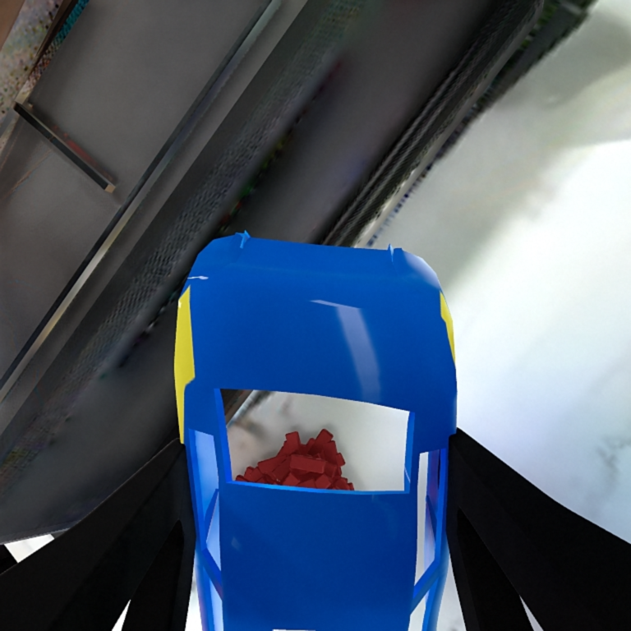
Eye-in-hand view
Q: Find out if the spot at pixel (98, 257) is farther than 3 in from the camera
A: yes
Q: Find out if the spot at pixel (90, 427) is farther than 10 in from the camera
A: no
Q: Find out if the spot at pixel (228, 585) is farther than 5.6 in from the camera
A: no
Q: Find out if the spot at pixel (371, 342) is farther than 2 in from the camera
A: yes
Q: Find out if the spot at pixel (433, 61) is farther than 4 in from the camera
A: yes
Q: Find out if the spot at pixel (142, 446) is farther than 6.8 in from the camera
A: yes
